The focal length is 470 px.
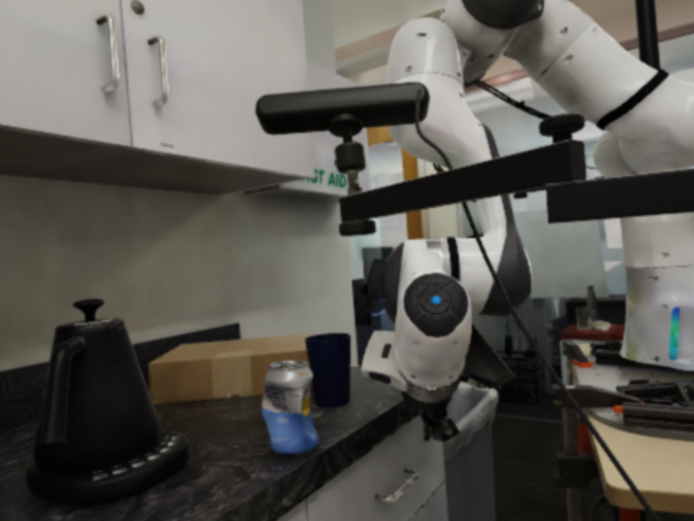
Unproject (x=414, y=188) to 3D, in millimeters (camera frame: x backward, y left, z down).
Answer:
(-404, -58, -61)

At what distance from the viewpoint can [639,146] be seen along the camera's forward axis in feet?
2.19

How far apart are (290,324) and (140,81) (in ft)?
2.99

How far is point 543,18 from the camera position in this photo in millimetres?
680

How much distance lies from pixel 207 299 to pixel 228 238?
0.602 ft

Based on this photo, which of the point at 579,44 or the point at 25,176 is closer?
the point at 579,44

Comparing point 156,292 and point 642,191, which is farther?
point 156,292

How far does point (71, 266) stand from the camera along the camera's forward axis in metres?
0.97

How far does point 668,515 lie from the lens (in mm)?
1857

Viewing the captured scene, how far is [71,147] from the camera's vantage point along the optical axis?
29.05 inches

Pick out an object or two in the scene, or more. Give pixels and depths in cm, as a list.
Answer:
- kettle lid (82, 326): 58.3 cm
- dark blue cup (334, 354): 80.6 cm
- black electric kettle (108, 401): 57.4 cm

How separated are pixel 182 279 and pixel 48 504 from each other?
69.5 cm

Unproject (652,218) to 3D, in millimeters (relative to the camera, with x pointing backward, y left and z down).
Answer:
(-686, -447, -61)

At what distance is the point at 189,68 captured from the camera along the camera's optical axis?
0.85m

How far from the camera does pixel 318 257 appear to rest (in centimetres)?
166.4

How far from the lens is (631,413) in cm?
57.1

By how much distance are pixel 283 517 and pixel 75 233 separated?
0.73 m

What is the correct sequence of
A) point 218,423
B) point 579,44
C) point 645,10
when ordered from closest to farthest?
point 579,44 → point 218,423 → point 645,10
